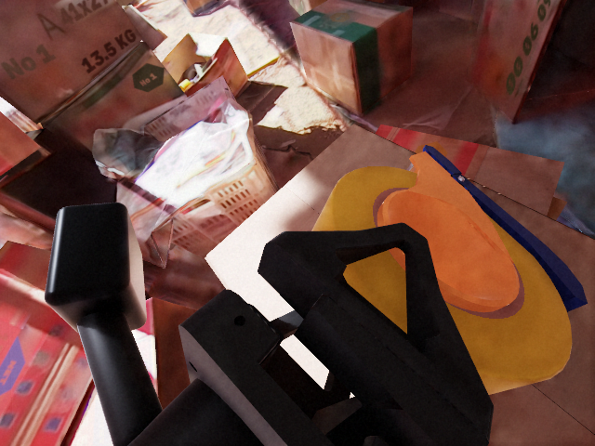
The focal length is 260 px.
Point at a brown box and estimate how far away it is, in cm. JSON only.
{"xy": [337, 55], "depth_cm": 94.3}
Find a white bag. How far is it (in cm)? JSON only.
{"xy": [227, 134], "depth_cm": 69.0}
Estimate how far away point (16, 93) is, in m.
0.683
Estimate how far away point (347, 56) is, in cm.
89.6
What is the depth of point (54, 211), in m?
0.700
